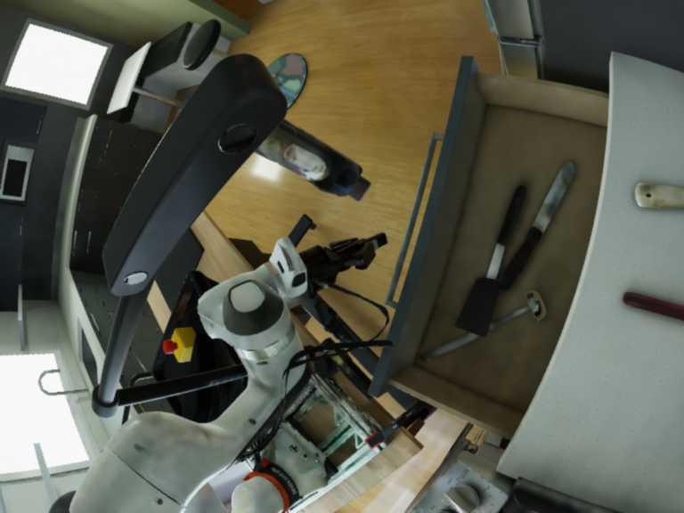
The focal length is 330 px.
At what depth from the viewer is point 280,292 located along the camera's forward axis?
49.6 centimetres

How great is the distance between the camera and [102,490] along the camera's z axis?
187 millimetres

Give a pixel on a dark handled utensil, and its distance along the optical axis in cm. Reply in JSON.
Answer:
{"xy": [559, 191], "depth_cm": 51.1}

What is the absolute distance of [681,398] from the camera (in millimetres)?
237

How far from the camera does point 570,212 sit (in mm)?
504

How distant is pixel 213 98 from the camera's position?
4.53 inches

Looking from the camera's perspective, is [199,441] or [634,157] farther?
[634,157]

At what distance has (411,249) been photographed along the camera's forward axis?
1.447 meters

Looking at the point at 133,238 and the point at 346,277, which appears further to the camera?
the point at 346,277

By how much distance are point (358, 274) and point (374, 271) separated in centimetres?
9.1

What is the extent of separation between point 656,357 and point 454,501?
1.162ft

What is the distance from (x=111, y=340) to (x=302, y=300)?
306 mm

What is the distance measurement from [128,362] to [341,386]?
158.2 centimetres

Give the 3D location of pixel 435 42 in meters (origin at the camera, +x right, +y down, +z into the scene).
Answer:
(0.487, -1.120, 1.401)

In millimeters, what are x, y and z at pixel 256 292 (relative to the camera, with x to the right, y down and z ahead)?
(-116, 49, 432)

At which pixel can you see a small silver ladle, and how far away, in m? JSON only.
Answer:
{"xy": [531, 297], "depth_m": 0.499}

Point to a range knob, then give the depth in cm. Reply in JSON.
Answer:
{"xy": [467, 494], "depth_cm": 37.5}

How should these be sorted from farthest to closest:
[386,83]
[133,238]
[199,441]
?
[386,83], [199,441], [133,238]

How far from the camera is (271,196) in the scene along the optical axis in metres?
1.986

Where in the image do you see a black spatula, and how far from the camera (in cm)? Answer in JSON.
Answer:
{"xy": [480, 321], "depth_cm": 54.6}

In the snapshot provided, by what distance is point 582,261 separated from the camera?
1.603 feet
